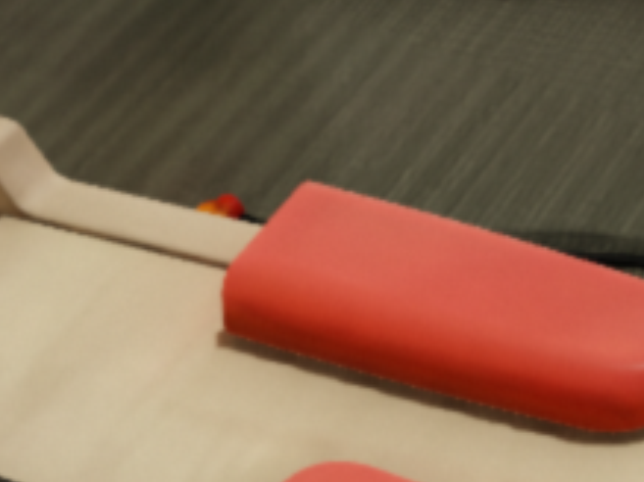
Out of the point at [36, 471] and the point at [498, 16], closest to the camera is the point at [36, 471].
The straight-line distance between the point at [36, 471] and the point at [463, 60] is 148 centimeters.
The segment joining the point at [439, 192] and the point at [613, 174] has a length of 13 centimeters.
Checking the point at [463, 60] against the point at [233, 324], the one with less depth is the point at [233, 324].
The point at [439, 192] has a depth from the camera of 191 centimeters.
